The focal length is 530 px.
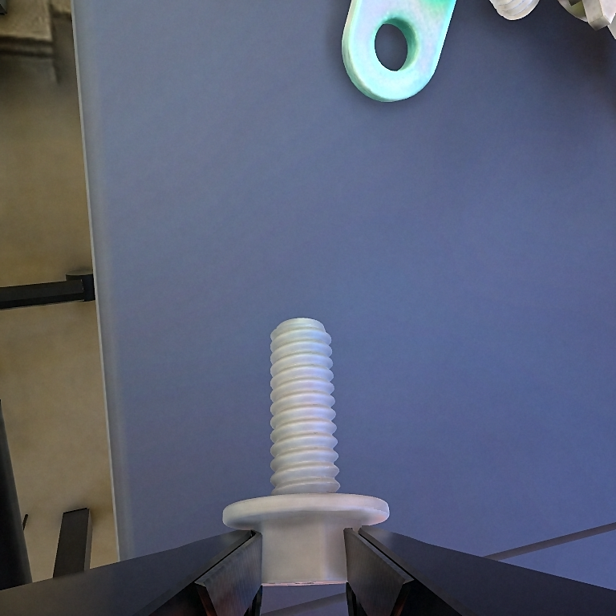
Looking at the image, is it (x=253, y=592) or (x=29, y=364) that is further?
(x=29, y=364)

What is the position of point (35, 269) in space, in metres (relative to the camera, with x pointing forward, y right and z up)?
(0.793, -0.408, 0.057)

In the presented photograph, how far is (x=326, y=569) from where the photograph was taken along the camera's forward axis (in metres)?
0.09

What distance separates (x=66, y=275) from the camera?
77.5cm

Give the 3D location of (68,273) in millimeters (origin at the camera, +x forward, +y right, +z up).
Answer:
(786, -355, 52)

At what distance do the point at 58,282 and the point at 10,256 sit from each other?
0.327 ft

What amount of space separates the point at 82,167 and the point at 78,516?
571 millimetres

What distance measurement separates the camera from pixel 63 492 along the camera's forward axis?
893 mm

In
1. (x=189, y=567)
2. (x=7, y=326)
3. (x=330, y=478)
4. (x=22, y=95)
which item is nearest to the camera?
(x=189, y=567)

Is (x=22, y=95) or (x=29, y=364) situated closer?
(x=22, y=95)

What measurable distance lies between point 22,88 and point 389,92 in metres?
0.74

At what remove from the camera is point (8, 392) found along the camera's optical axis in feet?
2.70

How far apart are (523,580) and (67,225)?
845mm

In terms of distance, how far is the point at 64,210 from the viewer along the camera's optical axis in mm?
786

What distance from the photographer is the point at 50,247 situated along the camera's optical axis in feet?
2.60

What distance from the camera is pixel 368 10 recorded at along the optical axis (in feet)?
0.54

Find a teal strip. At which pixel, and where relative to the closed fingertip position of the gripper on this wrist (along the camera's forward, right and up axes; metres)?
(362,71), offset (0.061, 0.018, 0.128)

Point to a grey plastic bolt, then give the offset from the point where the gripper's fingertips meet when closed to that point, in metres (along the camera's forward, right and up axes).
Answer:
(310,541), offset (-0.013, 0.001, 0.011)

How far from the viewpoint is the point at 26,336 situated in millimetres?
812
